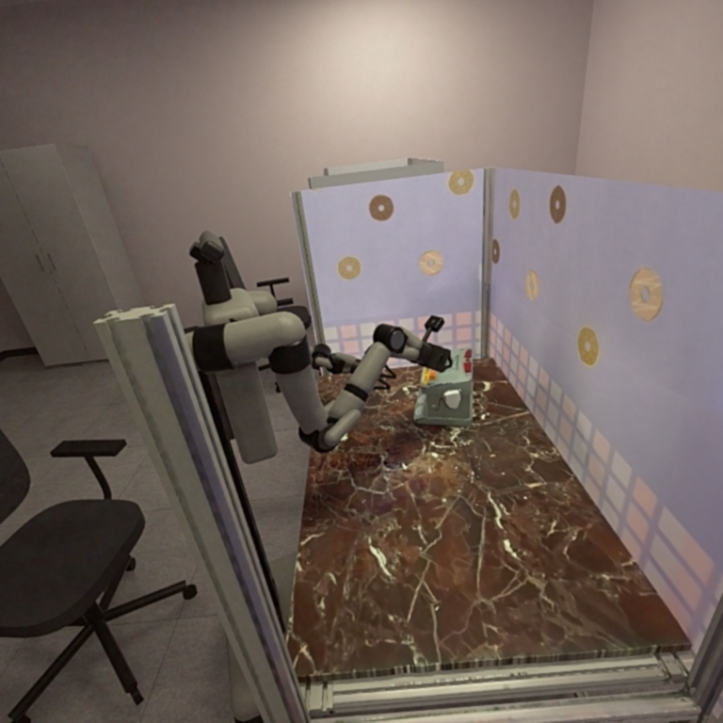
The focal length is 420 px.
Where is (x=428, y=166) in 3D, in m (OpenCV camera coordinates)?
(0.355, -1.030, 2.216)

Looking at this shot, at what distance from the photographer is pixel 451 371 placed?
1.312m

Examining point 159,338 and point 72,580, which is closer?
point 159,338

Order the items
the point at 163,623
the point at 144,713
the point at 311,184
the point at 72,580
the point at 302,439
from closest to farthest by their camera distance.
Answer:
the point at 302,439 → the point at 72,580 → the point at 144,713 → the point at 163,623 → the point at 311,184

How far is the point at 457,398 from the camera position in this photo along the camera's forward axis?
48.90 inches

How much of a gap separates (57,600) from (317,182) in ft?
6.704

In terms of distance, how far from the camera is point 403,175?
2.233 meters

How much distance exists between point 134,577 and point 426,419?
151.2cm

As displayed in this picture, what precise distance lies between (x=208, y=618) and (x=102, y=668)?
374 millimetres

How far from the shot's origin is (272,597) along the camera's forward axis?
1.327 meters

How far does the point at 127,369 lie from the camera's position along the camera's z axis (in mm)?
382

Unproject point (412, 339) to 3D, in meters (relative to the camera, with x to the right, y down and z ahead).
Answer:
(0.134, -0.058, 1.099)

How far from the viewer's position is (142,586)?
179.4 centimetres

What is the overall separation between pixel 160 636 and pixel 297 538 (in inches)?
24.35

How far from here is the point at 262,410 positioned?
3.315ft

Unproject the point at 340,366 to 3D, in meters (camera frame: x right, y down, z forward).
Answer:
(-0.069, 0.017, 1.373)

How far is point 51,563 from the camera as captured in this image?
1356 mm

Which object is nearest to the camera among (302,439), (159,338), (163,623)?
(159,338)

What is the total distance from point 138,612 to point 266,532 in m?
0.573

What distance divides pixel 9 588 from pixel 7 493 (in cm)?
33.0

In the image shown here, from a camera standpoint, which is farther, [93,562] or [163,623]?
[163,623]

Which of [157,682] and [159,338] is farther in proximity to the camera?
[157,682]

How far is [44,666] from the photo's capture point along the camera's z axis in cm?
154.3
